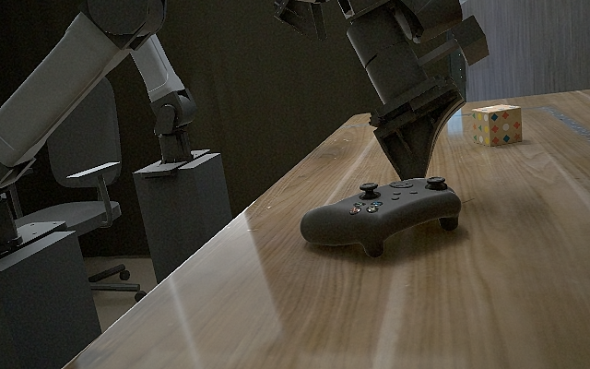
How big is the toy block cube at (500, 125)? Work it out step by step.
Physical size ≈ 7.6 cm
Edge pixels: (472, 127), (521, 124)
Size in pixels = √((521 − 472)² + (127 − 124)²) = 49 px
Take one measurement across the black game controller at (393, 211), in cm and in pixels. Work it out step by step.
Physical size ≈ 14.3 cm
Edge pixels: (310, 242), (453, 190)
Size in pixels = √((453 − 310)² + (242 − 190)²) = 152 px
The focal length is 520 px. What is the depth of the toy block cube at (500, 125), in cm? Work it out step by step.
Depth = focal length × physical size / size in pixels = 520 × 7.6 / 49 = 80.7 cm
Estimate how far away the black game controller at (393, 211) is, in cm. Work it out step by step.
Depth = focal length × physical size / size in pixels = 520 × 14.3 / 152 = 48.9 cm
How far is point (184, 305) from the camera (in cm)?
42.5
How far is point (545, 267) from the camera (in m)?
0.40
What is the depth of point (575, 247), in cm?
42.6
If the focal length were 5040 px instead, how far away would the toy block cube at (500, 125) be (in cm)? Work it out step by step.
Depth = focal length × physical size / size in pixels = 5040 × 7.6 / 49 = 781.7 cm
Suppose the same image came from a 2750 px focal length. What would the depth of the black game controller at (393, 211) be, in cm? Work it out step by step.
Depth = focal length × physical size / size in pixels = 2750 × 14.3 / 152 = 258.7 cm
